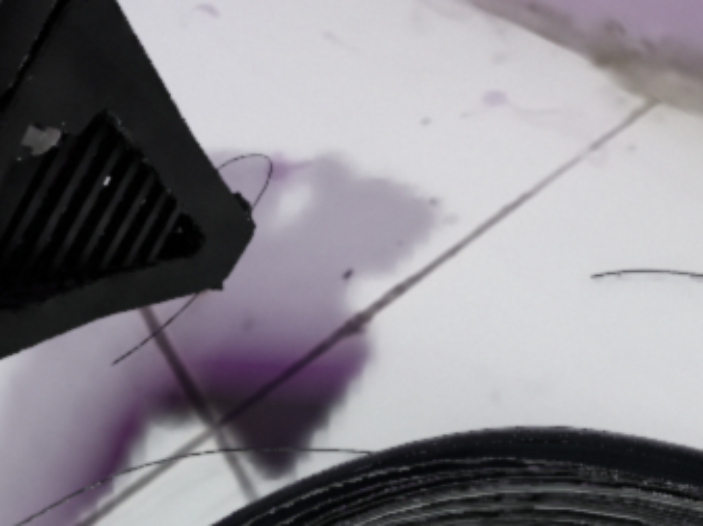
Question: Which of the two, the spot at (x=643, y=408) or the spot at (x=344, y=314), is further from the camera?
Answer: the spot at (x=344, y=314)

Question: Taking depth into account, what's the distance between the spot at (x=344, y=314) and the spot at (x=1, y=483)? No need to be exact. Say it as you would aloud.
Answer: seventeen centimetres

Question: Between the spot at (x=654, y=310) and the spot at (x=643, y=408), what's the distance? No need to be exact. Say it as you would aloud.
Answer: four centimetres

Question: I'd like the distance from the camera to the spot at (x=1, y=483). No need to be exact. Say it as you would aloud.
Answer: thirty-six centimetres

Question: Which has more distance from the camera: the spot at (x=344, y=472) or the spot at (x=115, y=53)?
Answer: the spot at (x=344, y=472)

